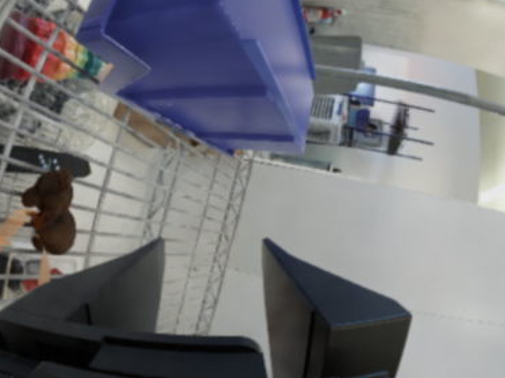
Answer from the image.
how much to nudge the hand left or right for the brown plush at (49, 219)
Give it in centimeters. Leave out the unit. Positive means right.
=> -10.2
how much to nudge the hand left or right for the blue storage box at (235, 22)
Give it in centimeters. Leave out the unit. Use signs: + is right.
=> 1.0
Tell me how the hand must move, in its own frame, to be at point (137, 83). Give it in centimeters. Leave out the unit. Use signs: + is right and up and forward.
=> -6.4, 10.4, 8.8
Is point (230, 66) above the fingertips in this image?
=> yes
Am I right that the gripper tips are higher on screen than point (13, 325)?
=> yes
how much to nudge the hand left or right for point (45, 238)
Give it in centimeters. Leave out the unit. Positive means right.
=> -11.0
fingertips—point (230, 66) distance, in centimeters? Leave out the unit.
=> 11.1
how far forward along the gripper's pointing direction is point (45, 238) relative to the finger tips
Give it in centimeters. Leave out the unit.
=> 3.1
